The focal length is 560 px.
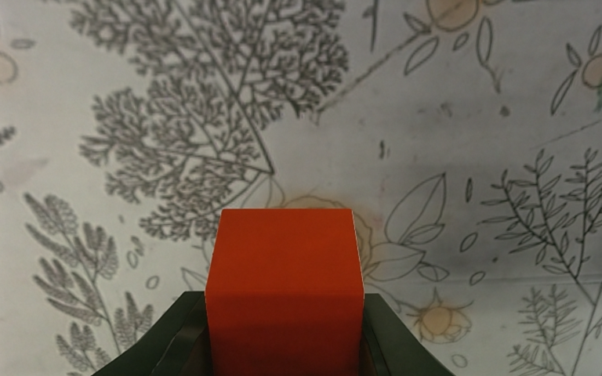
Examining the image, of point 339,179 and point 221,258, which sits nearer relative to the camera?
point 221,258

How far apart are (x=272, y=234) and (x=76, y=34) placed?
2.56 inches

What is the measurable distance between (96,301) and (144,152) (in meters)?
0.056

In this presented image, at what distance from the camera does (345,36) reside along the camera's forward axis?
0.126 meters

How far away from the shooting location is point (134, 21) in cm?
12.1

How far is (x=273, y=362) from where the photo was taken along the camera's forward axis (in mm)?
95

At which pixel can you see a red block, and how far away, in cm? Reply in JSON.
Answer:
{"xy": [278, 291], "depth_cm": 8.7}

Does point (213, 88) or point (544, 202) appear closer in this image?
point (213, 88)

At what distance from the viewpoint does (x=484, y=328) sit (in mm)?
186

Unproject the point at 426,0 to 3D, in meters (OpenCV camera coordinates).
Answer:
(0.027, -0.041, 0.123)

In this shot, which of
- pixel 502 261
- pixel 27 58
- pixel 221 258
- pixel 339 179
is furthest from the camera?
pixel 502 261

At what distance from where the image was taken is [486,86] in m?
0.135

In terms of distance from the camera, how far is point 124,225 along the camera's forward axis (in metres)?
0.153

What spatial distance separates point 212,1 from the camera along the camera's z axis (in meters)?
0.120

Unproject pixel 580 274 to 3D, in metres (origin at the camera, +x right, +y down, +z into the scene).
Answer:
(0.087, 0.027, 0.174)

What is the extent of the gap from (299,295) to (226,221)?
0.024 meters

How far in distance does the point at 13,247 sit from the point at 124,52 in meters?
0.069

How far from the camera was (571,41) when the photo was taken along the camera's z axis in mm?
130
